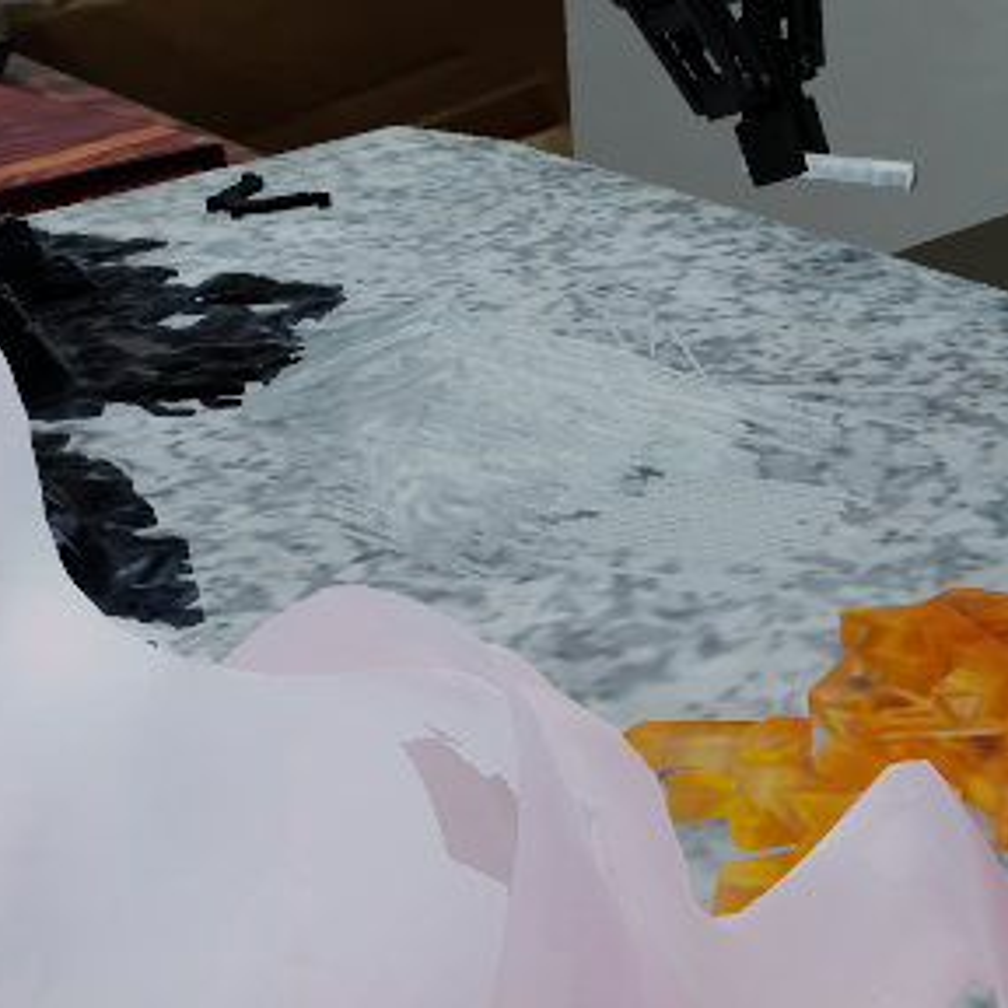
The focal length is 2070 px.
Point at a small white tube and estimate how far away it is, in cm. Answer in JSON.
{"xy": [887, 180], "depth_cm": 58.4}
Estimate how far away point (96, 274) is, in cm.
69.3
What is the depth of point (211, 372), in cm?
59.1
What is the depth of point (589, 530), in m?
0.481
